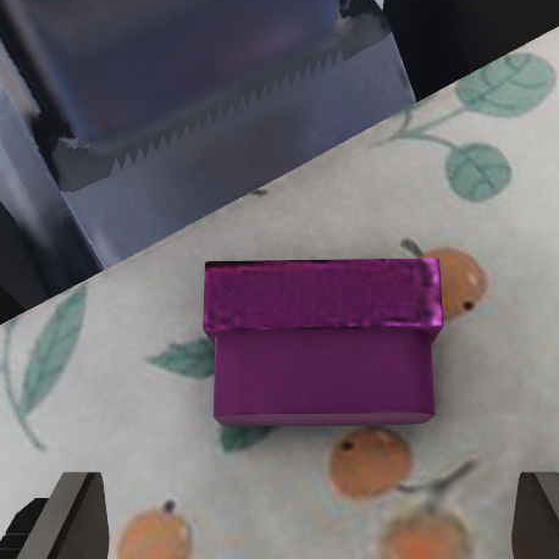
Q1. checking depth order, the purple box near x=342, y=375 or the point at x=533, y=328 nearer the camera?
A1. the purple box near x=342, y=375

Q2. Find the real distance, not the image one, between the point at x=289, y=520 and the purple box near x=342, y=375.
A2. 5 cm

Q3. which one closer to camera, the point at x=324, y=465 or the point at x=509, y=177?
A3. the point at x=324, y=465

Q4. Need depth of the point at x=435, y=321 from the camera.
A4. 19 cm

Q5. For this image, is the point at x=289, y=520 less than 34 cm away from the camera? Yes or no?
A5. yes

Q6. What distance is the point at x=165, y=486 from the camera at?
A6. 20 cm

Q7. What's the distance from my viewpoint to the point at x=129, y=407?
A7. 21 cm

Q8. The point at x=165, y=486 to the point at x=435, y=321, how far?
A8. 9 cm

